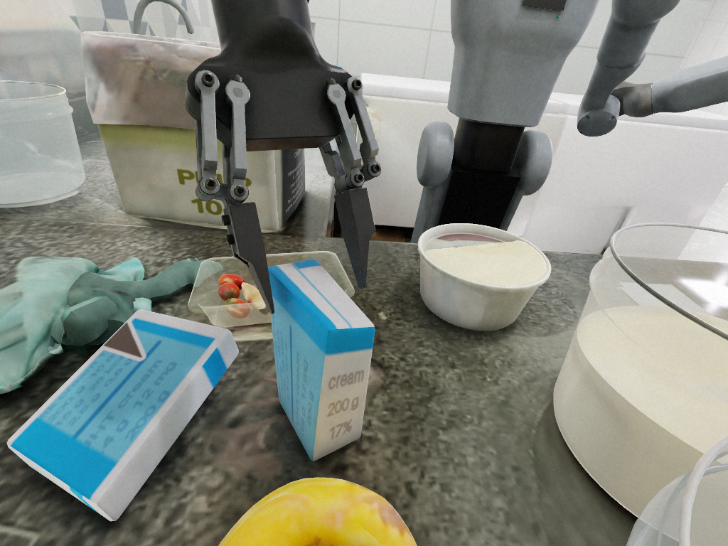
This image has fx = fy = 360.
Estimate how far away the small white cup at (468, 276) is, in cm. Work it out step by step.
Physical span ≈ 12.4 cm
Edge pixels: (420, 276), (548, 276)
Span in the image = 548 - 420 = 128 px
Depth = focal length * physical span / span in the image = 360 * 12.4 / 128 = 34.9 cm
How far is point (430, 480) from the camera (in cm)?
24.0
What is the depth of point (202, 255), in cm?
44.8
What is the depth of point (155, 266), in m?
0.418
